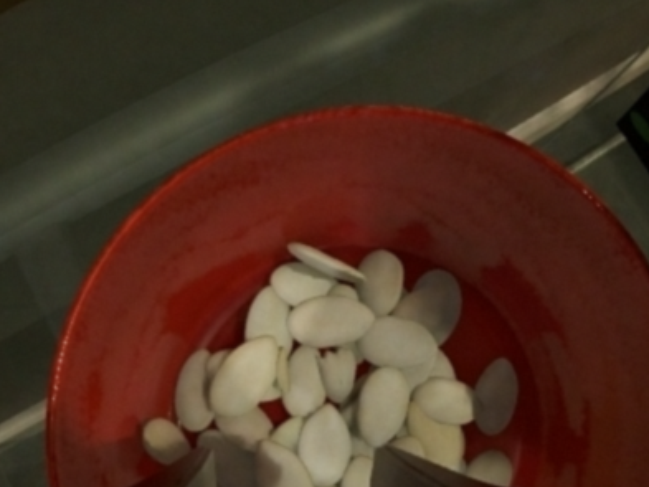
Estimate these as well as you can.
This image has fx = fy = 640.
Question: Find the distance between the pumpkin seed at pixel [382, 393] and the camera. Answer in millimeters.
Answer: 144 mm.

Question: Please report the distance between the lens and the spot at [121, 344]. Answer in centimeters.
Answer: 12.0 cm.

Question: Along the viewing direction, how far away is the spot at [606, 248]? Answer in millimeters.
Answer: 122 mm.

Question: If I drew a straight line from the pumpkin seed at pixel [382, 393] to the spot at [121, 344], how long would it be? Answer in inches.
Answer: 2.3 in.

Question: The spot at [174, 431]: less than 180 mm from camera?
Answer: Yes.

